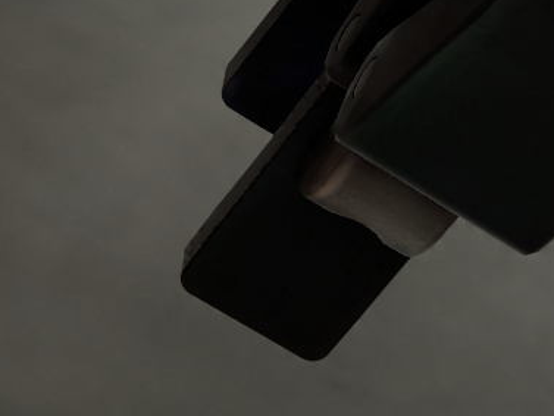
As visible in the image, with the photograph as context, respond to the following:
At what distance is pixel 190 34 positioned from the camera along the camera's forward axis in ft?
1.95

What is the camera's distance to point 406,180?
0.36m

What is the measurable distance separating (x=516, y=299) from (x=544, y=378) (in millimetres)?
21

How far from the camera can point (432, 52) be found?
34.7 centimetres

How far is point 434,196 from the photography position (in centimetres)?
36.6

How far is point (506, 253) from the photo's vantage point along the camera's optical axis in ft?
1.82

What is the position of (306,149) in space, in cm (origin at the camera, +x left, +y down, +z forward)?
(-0.4, -0.7, 39.5)

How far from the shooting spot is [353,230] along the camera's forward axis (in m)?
0.40

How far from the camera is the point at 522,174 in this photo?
358 millimetres

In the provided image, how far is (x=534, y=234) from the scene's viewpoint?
0.36m

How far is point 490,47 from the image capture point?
0.34 meters

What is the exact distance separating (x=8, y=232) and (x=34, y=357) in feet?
0.11

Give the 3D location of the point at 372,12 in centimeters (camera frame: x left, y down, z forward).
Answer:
(-1.1, -2.3, 37.9)

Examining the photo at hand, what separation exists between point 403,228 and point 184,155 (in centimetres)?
18.1

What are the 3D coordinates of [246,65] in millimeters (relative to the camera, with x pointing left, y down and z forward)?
(4, -19, 442)

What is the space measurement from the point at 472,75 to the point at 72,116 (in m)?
0.23
